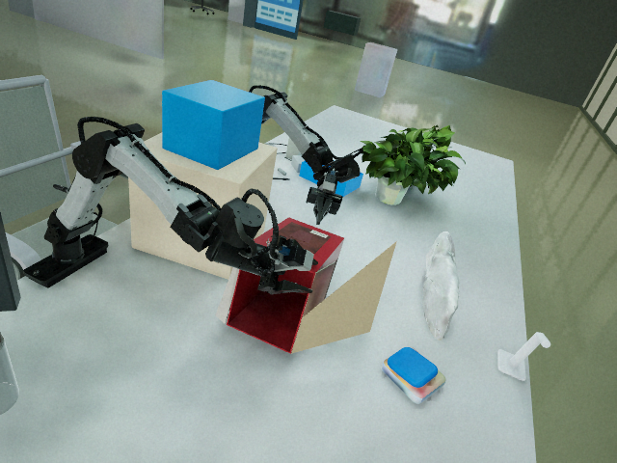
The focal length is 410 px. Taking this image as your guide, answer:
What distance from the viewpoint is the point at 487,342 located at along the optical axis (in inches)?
44.12

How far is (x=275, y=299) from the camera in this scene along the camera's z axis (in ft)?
3.513

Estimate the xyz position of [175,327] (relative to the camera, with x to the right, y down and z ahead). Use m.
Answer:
(-0.309, 0.223, 0.959)

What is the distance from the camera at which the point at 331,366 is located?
3.124 feet

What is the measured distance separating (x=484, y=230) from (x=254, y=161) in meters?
1.064

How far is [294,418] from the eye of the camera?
82.5 centimetres

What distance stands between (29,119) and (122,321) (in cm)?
104.4

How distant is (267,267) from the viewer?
0.769 meters

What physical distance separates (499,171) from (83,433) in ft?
7.580

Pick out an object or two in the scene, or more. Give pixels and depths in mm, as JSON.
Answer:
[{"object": "white stand", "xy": [512, 363], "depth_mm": 1042}, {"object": "potted green plant", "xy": [398, 165], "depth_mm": 1555}, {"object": "blue box", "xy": [216, 122], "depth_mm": 953}, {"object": "blue rounded block", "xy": [415, 377], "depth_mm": 907}]

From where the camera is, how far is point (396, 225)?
1.579 m

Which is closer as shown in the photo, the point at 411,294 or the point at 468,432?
the point at 468,432

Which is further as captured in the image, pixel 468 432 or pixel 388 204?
pixel 388 204

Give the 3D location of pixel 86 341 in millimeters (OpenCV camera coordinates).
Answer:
(-475, 236, 880)

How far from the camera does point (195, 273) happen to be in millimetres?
1128

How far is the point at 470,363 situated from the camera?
1046mm

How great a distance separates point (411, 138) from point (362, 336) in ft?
2.991

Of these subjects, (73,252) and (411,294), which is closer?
(73,252)
